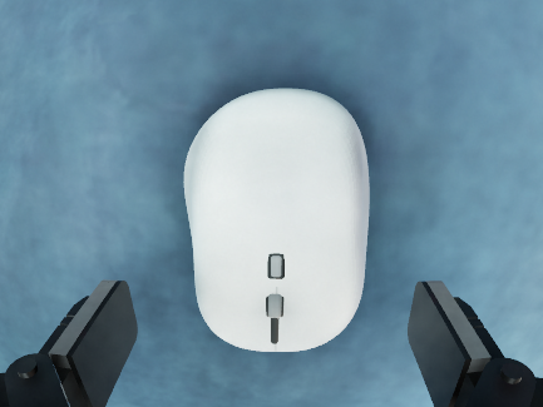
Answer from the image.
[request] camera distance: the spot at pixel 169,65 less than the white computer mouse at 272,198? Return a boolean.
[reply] False
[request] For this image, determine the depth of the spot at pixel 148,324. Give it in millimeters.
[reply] 159 millimeters.
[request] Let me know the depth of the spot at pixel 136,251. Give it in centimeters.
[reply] 14.6 centimeters.
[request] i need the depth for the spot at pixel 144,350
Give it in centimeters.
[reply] 16.5 centimeters.
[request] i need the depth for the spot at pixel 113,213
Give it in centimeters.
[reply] 14.1 centimeters.
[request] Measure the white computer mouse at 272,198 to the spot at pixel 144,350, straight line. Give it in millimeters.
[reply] 111 millimeters.
